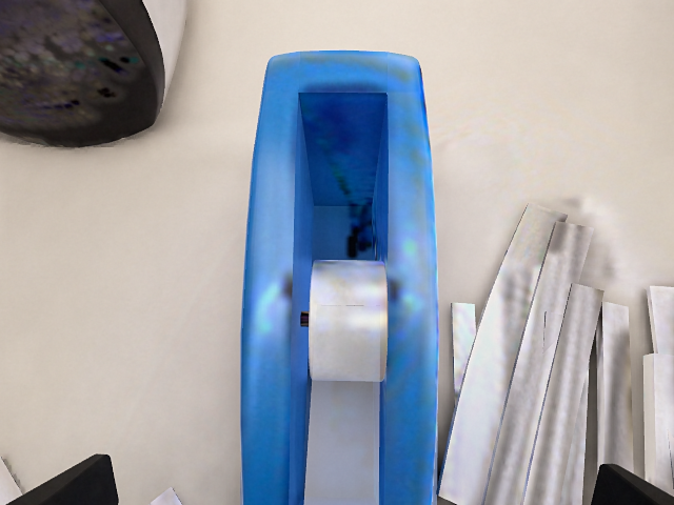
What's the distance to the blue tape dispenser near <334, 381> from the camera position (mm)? 131 millimetres
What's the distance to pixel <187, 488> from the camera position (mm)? 211 millimetres
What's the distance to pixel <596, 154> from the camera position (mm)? 265 millimetres
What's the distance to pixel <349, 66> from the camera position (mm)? 163 millimetres
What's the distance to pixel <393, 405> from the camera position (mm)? 149 millimetres
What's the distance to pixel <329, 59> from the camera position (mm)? 164 millimetres
